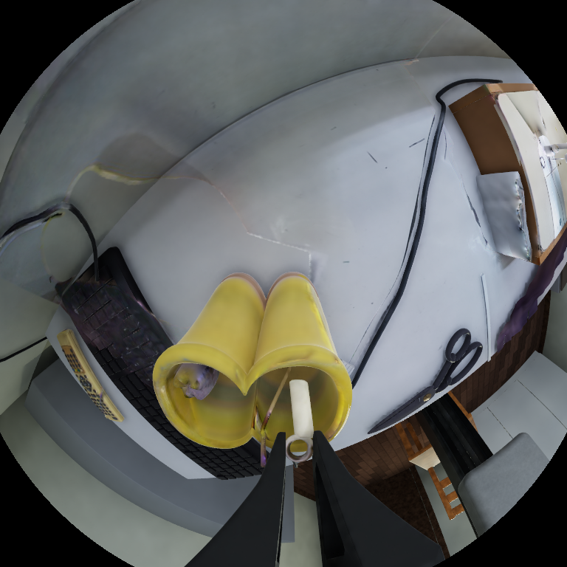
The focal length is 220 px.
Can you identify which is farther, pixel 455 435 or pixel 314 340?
pixel 455 435

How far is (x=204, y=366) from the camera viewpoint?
0.104m

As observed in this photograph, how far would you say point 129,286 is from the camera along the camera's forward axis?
0.198m

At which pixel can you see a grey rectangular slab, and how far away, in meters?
(509, 232), 0.152 meters

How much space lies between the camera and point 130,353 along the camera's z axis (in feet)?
0.717

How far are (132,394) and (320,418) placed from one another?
271mm

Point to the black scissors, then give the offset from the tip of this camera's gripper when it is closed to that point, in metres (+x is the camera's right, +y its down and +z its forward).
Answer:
(451, 361), offset (0.219, 0.033, 0.139)

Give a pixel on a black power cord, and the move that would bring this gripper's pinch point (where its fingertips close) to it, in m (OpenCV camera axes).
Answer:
[416,239], offset (0.125, -0.116, 0.104)

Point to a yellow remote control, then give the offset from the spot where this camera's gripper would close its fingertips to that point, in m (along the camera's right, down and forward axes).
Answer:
(92, 387), offset (-0.324, 0.101, 0.153)

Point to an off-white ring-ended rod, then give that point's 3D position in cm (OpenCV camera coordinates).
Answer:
(305, 421), at (1.0, 6.5, 9.0)

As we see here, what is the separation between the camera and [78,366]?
22.8 cm

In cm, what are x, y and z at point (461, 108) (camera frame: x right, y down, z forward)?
(19.8, -19.4, 13.1)

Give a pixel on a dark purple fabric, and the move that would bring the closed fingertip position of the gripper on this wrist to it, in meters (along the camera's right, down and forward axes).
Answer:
[531, 306], offset (0.423, -0.033, 0.120)

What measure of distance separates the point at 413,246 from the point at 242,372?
0.637ft

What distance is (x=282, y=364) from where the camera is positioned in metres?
0.088

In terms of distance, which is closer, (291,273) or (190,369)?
(190,369)

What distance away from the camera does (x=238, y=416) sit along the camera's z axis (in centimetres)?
12.8

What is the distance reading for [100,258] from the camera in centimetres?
18.8

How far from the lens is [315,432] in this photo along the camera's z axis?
0.081 metres

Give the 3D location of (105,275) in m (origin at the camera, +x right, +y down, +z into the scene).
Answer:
(-0.196, -0.009, 0.188)

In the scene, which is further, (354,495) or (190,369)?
(190,369)

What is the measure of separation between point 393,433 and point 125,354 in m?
1.872

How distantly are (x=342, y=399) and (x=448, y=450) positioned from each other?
556 mm
